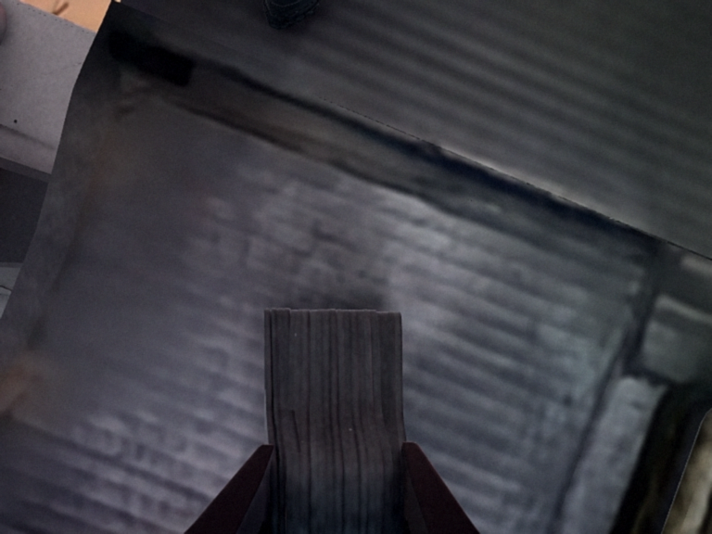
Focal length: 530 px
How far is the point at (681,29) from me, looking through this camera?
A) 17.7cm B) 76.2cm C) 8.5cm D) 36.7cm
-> A
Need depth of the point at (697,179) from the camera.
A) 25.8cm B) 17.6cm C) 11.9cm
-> B
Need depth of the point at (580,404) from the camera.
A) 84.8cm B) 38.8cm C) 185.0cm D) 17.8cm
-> D
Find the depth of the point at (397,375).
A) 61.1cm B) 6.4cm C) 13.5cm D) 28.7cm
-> C
